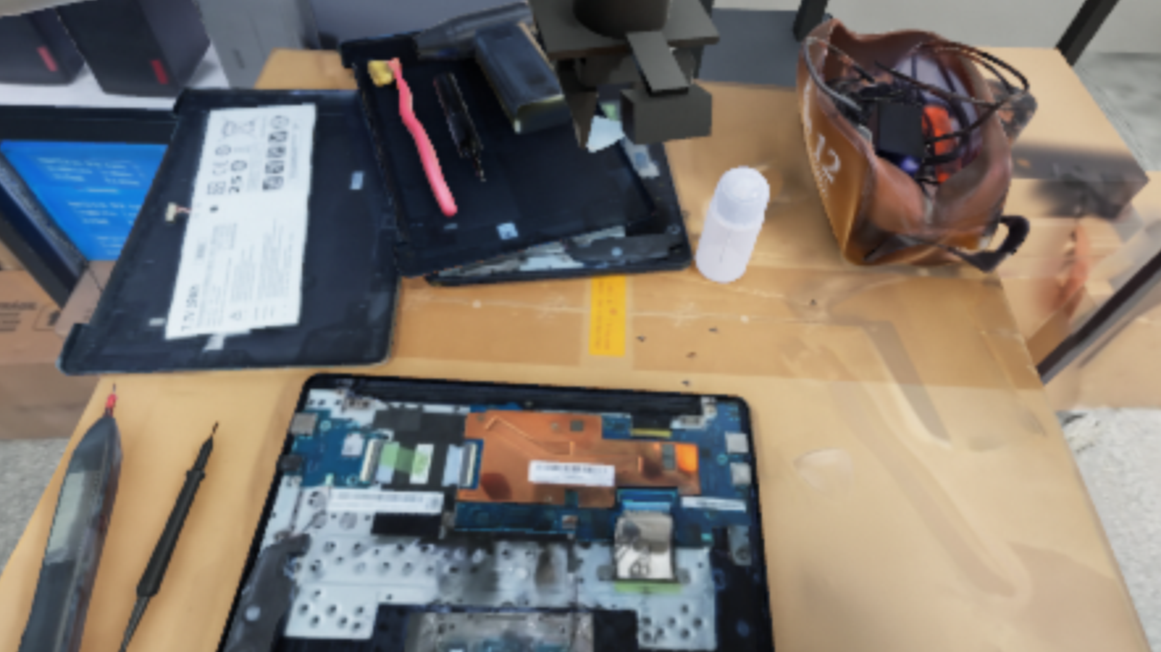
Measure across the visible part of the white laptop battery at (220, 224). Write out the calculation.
Physical span ~ 10.4 cm
Edge pixels: (168, 221), (307, 230)
Span in pixels = sqrt((307 - 168)**2 + (230 - 221)**2) = 139 px
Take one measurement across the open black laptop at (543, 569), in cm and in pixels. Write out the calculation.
Physical span ~ 29.2 cm
Edge pixels: (244, 565), (766, 573)
Span in pixels = sqrt((766 - 244)**2 + (573 - 565)**2) = 522 px
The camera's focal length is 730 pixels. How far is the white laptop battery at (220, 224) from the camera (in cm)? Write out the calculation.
Distance = focal length * physical span / span in pixels = 730 * 10.4 / 139 = 54.6 cm
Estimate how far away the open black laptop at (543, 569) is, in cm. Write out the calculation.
Distance = focal length * physical span / span in pixels = 730 * 29.2 / 522 = 40.8 cm
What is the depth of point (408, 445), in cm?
45.3
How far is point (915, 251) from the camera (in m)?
0.565
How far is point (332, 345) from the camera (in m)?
0.502
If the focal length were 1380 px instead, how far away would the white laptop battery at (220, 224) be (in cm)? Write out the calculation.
Distance = focal length * physical span / span in pixels = 1380 * 10.4 / 139 = 103.3 cm
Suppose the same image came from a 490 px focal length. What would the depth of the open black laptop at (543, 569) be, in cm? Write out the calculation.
Distance = focal length * physical span / span in pixels = 490 * 29.2 / 522 = 27.4 cm
